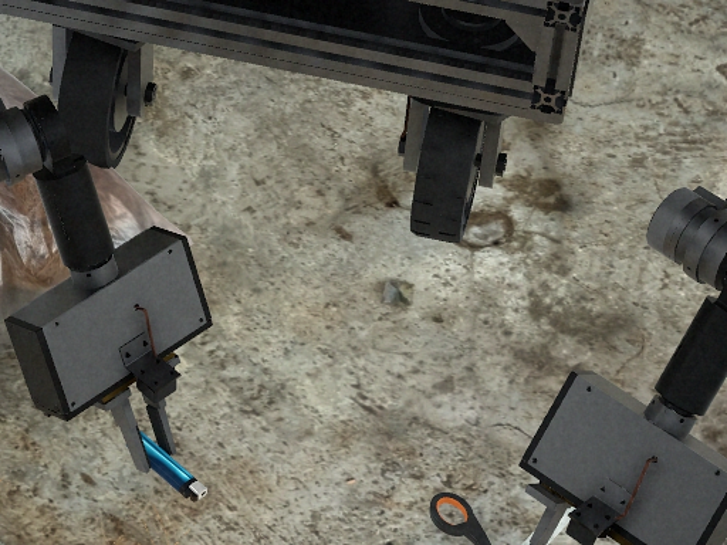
the blue lighter @ x=196, y=490 depth (from camera) - 7.2 ft.
point x=612, y=470 distance from lens - 6.6 ft.
the blue lighter @ x=196, y=490 to the scissors @ x=474, y=530 dist - 0.7 ft.
depth of the scissors @ x=474, y=530 - 7.3 ft.
Distance (point x=585, y=376, point x=521, y=36) - 1.0 ft.
depth to point x=484, y=107 - 7.3 ft.
point x=80, y=274 z-depth - 6.9 ft.
